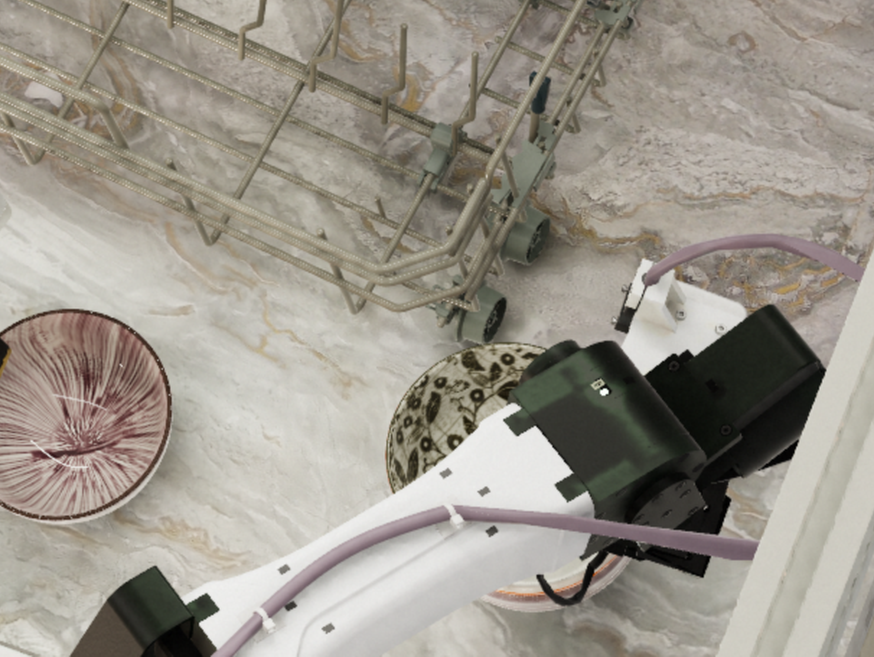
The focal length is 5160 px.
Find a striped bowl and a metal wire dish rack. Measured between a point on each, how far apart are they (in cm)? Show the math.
Striped bowl: pixel (95, 439), depth ≈ 268.9 cm
Metal wire dish rack: pixel (527, 238), depth ≈ 267.3 cm
Difference in the image plane ≈ 24.7 cm
Depth difference = 268.9 - 267.3 = 1.6 cm
Distance = sqrt(difference in the image plane^2 + depth difference^2) = sqrt(24.7^2 + 1.6^2) = 24.8 cm
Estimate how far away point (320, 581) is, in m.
2.197
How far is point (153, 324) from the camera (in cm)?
272.3
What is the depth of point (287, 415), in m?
2.693
